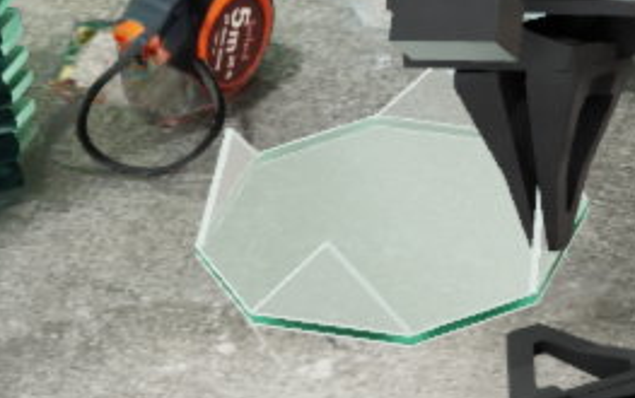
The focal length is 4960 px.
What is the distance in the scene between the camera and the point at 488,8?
1800mm

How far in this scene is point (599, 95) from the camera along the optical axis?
1.915 meters

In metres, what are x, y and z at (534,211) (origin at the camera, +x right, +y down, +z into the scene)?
(0.083, 0.005, 1.901)

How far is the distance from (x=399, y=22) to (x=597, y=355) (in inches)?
5.66

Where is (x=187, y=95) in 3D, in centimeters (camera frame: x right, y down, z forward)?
(-5.6, -4.5, 213.3)

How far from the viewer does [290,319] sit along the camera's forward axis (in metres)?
1.897

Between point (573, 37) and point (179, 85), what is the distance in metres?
0.271

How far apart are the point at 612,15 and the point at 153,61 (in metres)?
0.287

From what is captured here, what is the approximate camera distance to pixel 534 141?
188.3 centimetres

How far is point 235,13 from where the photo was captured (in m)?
2.141

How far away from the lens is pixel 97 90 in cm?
211.9

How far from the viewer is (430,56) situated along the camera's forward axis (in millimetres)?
1826

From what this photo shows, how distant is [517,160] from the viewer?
188.7 cm

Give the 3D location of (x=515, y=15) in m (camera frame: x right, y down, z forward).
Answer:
(0.072, -0.067, 1.813)

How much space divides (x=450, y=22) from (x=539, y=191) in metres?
0.114

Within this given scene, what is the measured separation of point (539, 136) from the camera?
1.881m
